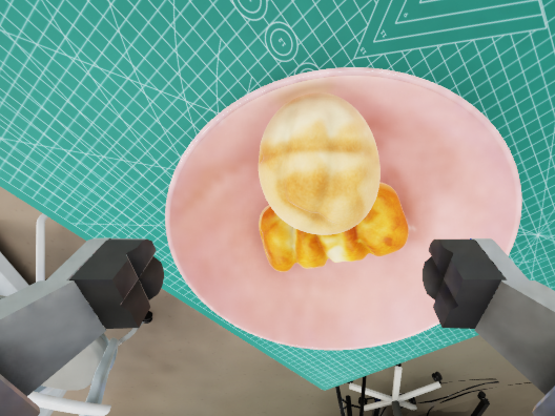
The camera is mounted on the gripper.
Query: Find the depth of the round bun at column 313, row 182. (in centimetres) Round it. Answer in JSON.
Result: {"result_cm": 14}
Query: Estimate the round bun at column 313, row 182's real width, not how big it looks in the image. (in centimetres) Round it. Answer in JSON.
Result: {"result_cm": 7}
